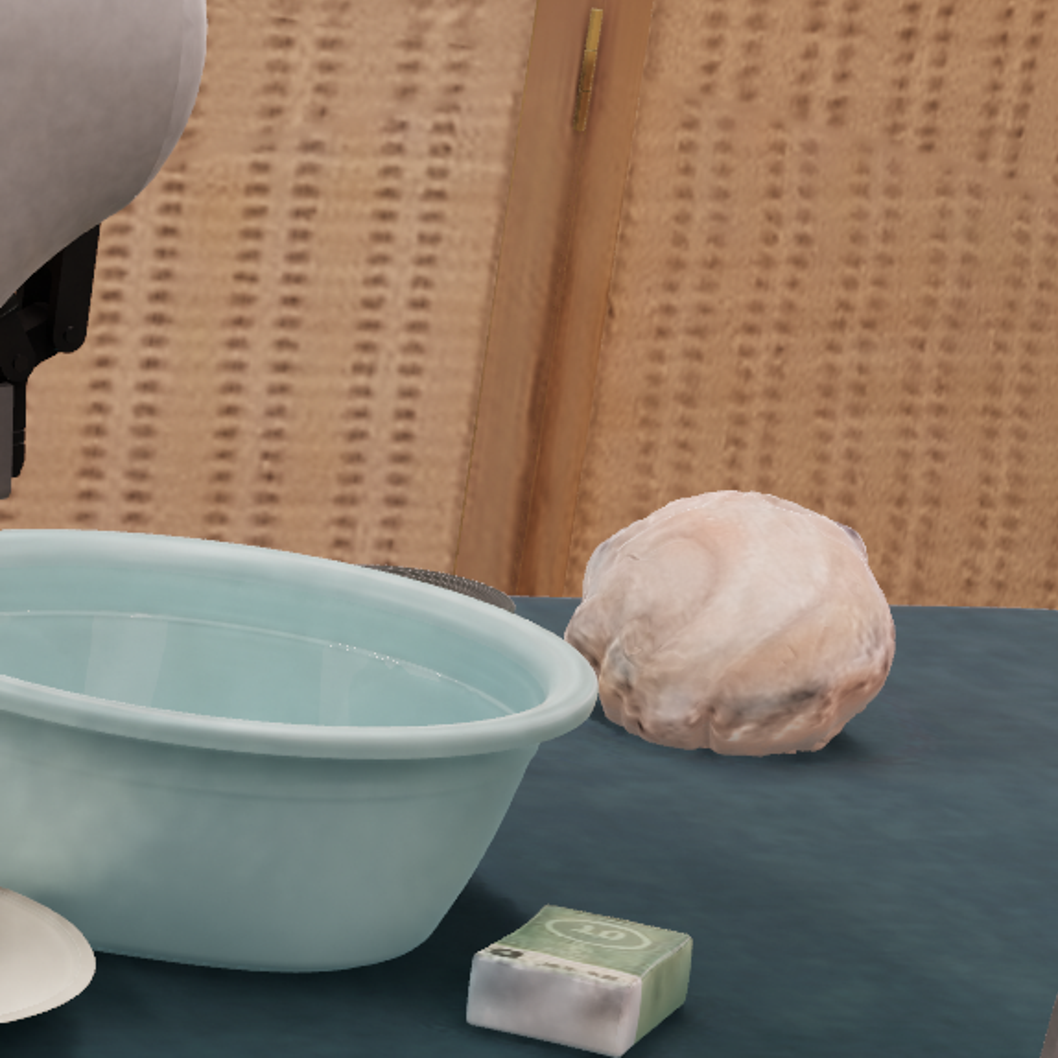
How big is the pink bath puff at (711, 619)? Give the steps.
Physical span ≈ 12.3 cm
Endpoints: (582, 602), (893, 644)
Span in the image = √((893 − 582)² + (644 − 602)²) = 314 px
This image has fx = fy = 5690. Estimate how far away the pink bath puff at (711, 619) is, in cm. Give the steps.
Depth = focal length × physical span ÷ span in the image = 5690 × 12.3 ÷ 314 = 222.9 cm
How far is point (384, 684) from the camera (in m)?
1.999
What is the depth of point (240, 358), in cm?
273.8
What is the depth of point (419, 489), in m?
2.743
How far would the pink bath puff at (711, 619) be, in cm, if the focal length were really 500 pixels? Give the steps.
Depth = focal length × physical span ÷ span in the image = 500 × 12.3 ÷ 314 = 19.6 cm
